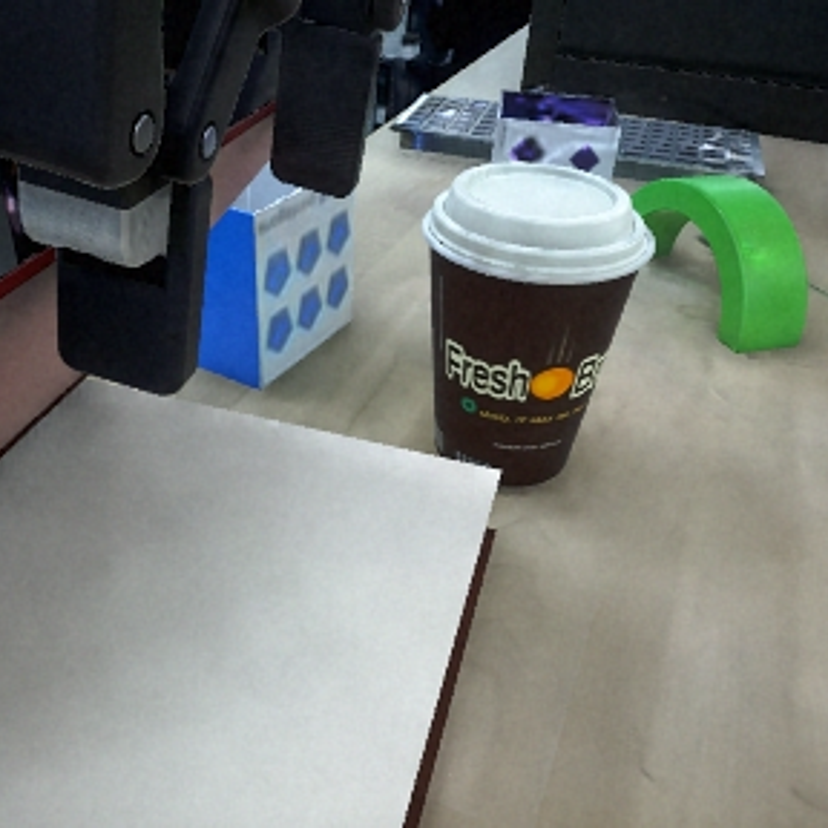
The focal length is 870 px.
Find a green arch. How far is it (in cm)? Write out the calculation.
Location: (774, 300)
Endpoints: (675, 178), (799, 336)
Size in pixels = sqrt((799 - 675)^2 + (336 - 178)^2) = 201 px
True size ≈ 11.3 cm
Depth = focal length * true size / size in pixels = 870 * 11.3 / 201 = 48.9 cm
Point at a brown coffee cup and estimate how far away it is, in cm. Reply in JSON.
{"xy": [504, 329], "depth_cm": 32.5}
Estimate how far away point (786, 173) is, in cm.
73.0
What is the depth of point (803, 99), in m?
0.793
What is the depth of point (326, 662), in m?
0.253
